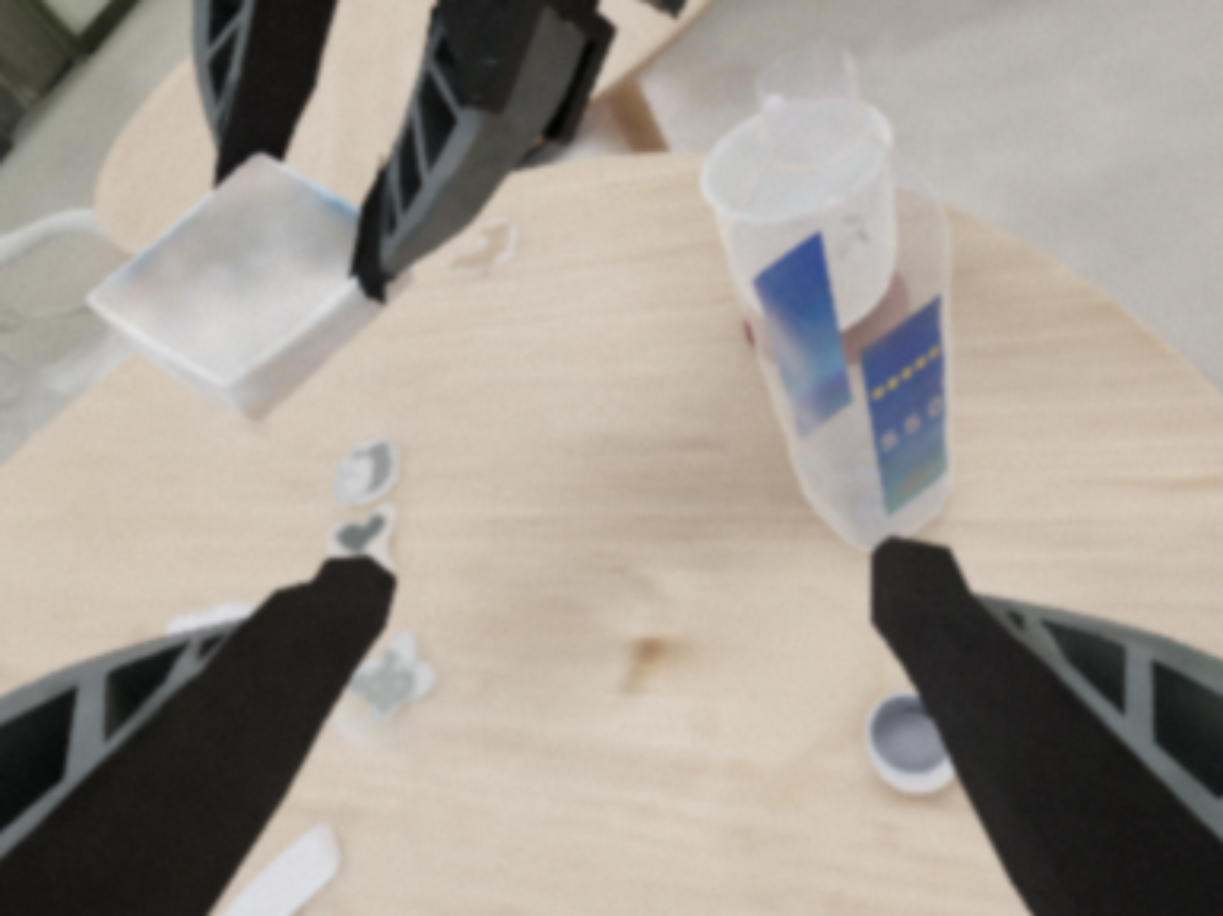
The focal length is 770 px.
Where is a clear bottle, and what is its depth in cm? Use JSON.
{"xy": [853, 286], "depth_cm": 22.5}
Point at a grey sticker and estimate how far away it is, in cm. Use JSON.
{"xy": [410, 676], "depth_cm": 39.7}
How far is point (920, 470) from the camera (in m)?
0.314
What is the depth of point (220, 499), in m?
0.539
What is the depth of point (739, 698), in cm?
33.6
